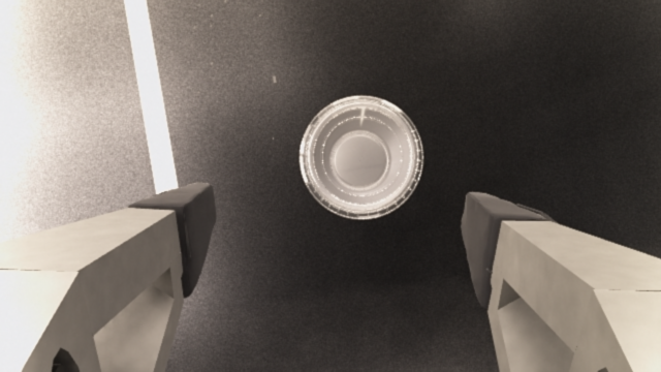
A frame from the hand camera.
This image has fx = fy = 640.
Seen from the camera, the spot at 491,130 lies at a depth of 28.3 centimetres.
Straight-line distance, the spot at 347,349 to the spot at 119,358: 16.5 centimetres.
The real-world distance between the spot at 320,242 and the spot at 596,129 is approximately 13.1 centimetres.
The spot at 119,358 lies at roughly 13.1 centimetres from the camera.
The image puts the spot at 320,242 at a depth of 28.4 centimetres.
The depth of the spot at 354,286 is 28.3 centimetres.
